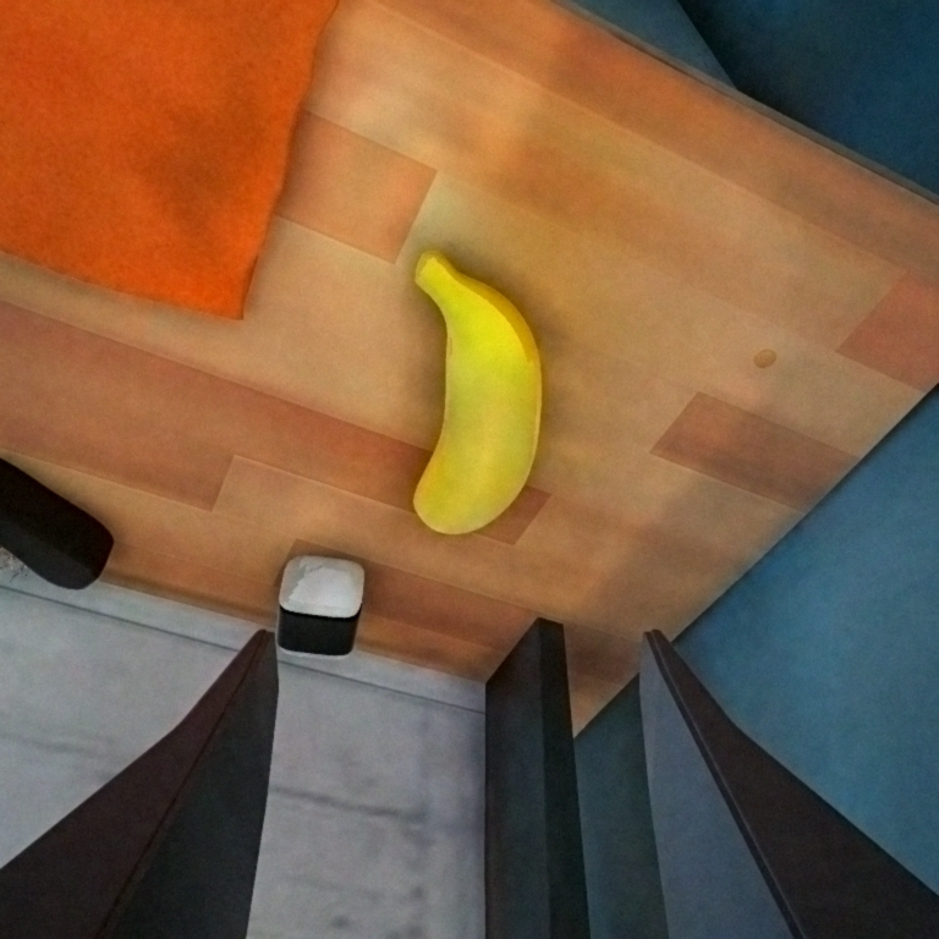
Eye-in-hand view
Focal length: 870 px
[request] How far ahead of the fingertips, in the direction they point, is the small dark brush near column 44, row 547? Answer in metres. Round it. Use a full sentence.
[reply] Along the gripper's pointing direction, the small dark brush near column 44, row 547 lies ahead of the fingertips by 0.14m.
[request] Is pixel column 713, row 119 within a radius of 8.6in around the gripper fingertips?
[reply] yes
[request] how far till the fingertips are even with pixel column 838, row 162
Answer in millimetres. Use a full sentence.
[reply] For the fingertips to be even with pixel column 838, row 162, the arm must advance 118mm.
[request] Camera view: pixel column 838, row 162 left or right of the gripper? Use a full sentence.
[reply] The lateral correction needed for pixel column 838, row 162 is to the right.
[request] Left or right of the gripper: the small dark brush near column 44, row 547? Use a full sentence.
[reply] In the photo, the small dark brush near column 44, row 547 is found to the left of the gripper.
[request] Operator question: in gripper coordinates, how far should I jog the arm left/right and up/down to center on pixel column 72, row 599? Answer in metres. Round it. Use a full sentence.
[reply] To center pixel column 72, row 599 on the tool axis, the gripper moves 0.15m to the left and 0.08m down.
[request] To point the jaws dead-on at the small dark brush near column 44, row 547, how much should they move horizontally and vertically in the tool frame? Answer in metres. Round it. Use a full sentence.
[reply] Aligning the claw with the small dark brush near column 44, row 547 in gripper coordinates takes 0.14m to the left and 0.04m down.
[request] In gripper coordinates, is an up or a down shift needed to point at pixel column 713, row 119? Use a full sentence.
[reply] In the tool frame, the vertical direction toward pixel column 713, row 119 is up.
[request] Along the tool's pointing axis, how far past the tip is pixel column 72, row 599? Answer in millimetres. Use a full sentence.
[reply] Along where the gripper points, the separation between its tips and pixel column 72, row 599 is 171mm.
